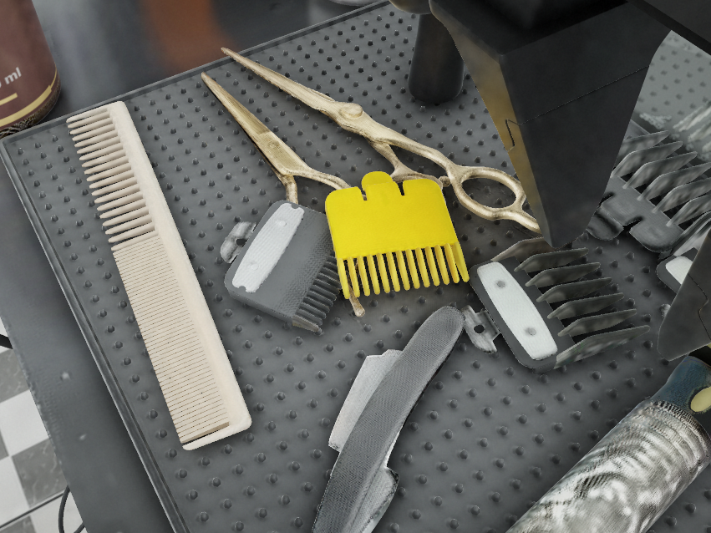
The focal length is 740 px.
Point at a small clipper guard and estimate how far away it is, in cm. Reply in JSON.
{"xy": [286, 281], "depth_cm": 27.5}
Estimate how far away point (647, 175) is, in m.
0.302
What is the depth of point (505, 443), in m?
0.242
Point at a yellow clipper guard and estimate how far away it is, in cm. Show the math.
Position in the image: (356, 226)
Edges: (333, 244), (451, 220)
Apparent span = sqrt((451 - 333)^2 + (244 - 220)^2) = 120 px
Real span ≈ 4.6 cm
Depth = focal length * real span / apparent span = 740 * 4.6 / 120 = 28.4 cm
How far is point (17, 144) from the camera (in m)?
0.343
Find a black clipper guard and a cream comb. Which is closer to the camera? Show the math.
Black clipper guard: pixel (533, 347), depth ≈ 25.4 cm
Cream comb: pixel (171, 278), depth ≈ 28.3 cm
Depths: 25.4 < 28.3
Answer: black clipper guard
